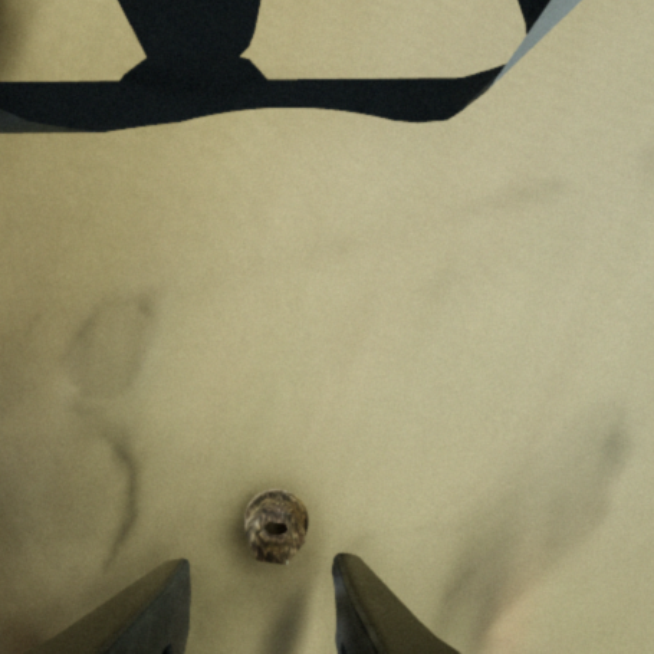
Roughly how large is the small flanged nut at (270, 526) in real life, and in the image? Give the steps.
Physical span ≈ 1.5 cm
Opposite edges: (244, 526), (307, 526)
Span in pixels = 307 - 244 = 63 px
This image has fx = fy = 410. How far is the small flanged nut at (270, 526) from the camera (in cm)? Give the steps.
Distance = focal length · physical span / span in pixels = 410 · 1.5 / 63 = 9.8 cm
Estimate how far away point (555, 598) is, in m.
0.098
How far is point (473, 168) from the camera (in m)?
0.095
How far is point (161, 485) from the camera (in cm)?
9.8
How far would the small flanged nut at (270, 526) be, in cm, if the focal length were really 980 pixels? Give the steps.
Distance = focal length · physical span / span in pixels = 980 · 1.5 / 63 = 23.3 cm
